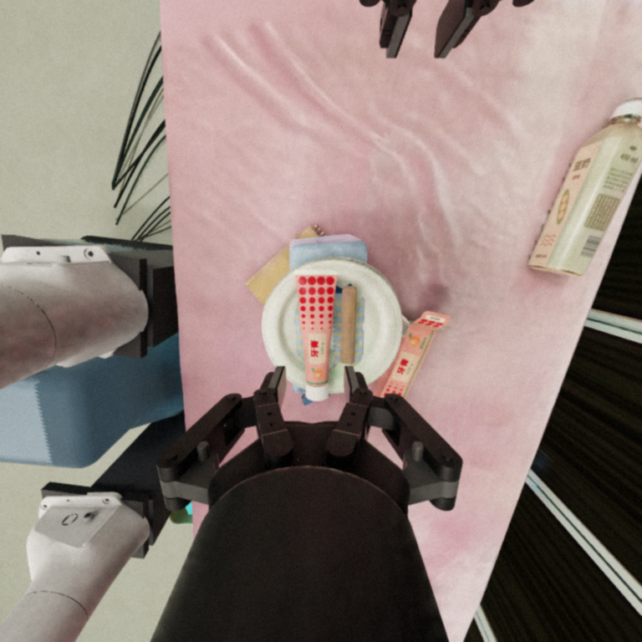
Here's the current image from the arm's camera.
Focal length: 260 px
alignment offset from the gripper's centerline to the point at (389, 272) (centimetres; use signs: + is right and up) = [11.7, 6.0]
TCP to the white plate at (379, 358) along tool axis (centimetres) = 12.9
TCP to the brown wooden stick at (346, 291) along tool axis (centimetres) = 12.5
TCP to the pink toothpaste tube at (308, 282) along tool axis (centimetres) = 12.2
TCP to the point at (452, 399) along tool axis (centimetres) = 24.5
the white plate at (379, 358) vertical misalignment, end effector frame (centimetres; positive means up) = -4.1
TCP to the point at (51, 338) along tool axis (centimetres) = 8.6
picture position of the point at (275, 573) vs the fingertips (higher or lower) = lower
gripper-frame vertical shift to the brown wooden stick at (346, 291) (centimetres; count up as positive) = 4.9
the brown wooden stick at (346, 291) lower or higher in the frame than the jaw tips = higher
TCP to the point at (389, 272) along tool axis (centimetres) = 24.4
